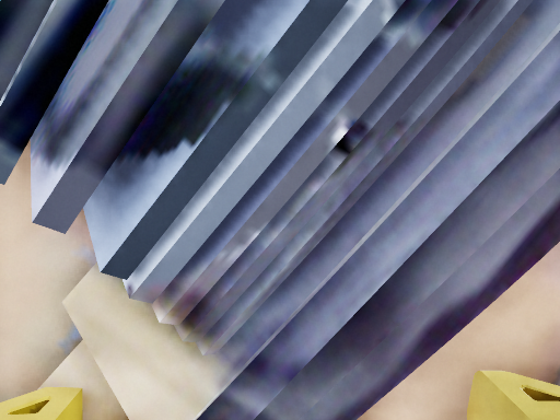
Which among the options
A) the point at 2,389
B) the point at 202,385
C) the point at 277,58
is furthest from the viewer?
the point at 2,389

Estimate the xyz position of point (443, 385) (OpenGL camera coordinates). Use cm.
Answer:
(3.7, -3.9, -11.3)

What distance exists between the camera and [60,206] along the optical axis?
5.2 cm

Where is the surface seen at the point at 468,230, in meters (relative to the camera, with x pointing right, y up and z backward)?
(0.032, -0.003, -0.086)

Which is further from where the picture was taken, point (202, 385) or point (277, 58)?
point (202, 385)

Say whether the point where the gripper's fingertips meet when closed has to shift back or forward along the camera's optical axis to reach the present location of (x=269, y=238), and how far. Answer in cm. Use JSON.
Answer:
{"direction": "back", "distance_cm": 3.0}

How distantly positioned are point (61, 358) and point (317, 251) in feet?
0.193

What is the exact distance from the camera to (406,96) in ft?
0.204

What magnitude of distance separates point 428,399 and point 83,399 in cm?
7.3

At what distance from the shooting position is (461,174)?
0.078 metres

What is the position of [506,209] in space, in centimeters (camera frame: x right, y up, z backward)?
(3.9, 0.0, -8.6)

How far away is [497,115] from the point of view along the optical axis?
7.7 cm

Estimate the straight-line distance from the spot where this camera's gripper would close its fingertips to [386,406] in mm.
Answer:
31

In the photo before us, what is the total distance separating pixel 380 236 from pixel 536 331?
2.27 inches

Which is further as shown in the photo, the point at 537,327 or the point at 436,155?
the point at 537,327

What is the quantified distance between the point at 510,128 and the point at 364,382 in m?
0.051

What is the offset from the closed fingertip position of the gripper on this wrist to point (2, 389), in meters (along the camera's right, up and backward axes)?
(-0.056, -0.002, -0.005)

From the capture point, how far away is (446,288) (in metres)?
0.092

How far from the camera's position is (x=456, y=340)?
0.110 meters

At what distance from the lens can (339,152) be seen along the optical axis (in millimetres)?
63

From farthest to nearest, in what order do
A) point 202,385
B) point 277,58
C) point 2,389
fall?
point 2,389
point 202,385
point 277,58

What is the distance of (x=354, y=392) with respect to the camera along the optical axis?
3.69 inches

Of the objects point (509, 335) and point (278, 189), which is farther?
point (509, 335)

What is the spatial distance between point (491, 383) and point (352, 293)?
30 millimetres

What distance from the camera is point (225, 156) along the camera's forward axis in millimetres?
58

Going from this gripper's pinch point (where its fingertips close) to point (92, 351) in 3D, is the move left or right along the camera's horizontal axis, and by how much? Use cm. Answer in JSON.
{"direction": "left", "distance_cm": 3.2}

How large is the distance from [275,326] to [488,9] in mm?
51
